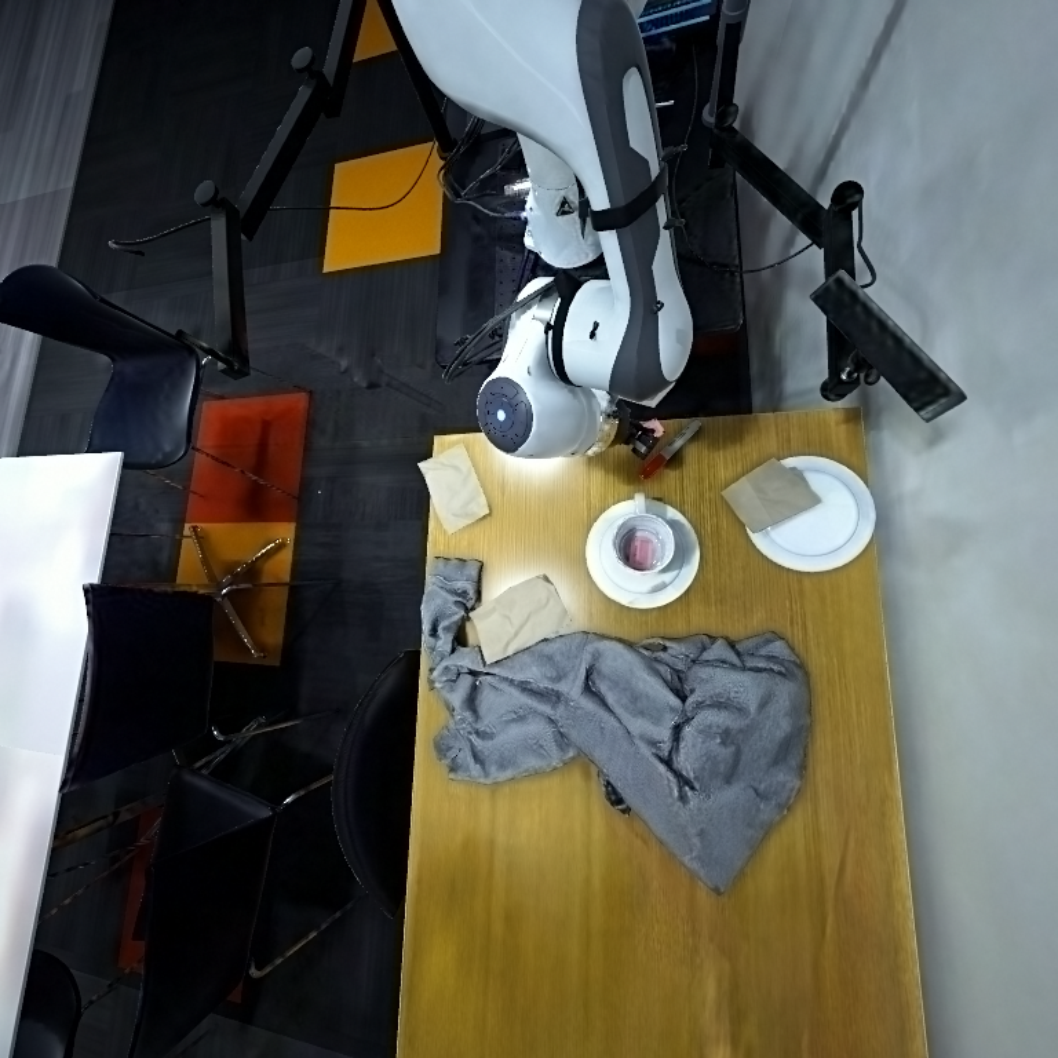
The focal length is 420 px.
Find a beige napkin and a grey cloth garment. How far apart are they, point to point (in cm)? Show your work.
Beige napkin: at (459, 506), depth: about 81.3 cm
Grey cloth garment: at (707, 718), depth: about 57.3 cm
Offset in the image plane: about 48.6 cm
Depth offset = 81.3 - 57.3 = 24.0 cm
Distance = sqrt(offset in the image plane^2 + depth offset^2) = sqrt(48.6^2 + 24.0^2) = 54.2 cm
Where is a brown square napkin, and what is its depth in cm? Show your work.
Position in the image: (784, 493)
Edge pixels: (755, 468), (786, 519)
Apparent span = sqrt((786 - 755)^2 + (519 - 468)^2) = 60 px
True span: about 9.4 cm
Distance = focal length * true span / apparent span = 420 * 9.4 / 60 = 65.8 cm
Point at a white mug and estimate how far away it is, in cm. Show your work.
Position in the image: (663, 537)
Edge pixels: (624, 519), (662, 568)
Apparent span = sqrt((662 - 624)^2 + (568 - 519)^2) = 62 px
True span: about 8.9 cm
Distance = focal length * true span / apparent span = 420 * 8.9 / 62 = 60.3 cm
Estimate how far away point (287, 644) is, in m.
1.755
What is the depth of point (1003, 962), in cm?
48.3
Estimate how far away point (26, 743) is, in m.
1.037
